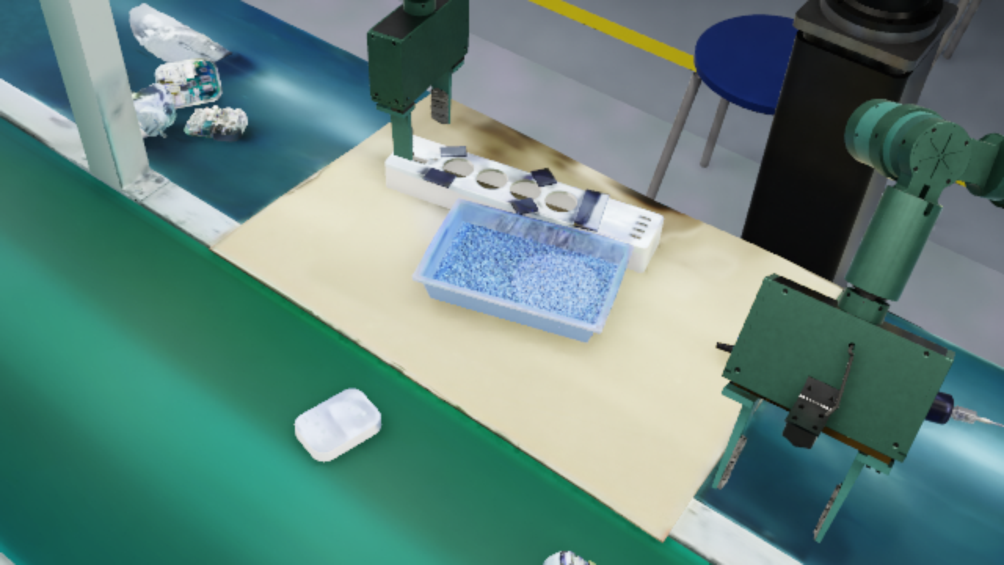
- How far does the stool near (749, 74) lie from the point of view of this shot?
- About 213 centimetres.
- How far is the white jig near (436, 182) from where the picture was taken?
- About 137 centimetres.
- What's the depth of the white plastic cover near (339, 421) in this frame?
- About 115 centimetres.
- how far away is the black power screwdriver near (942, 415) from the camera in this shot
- About 118 centimetres.
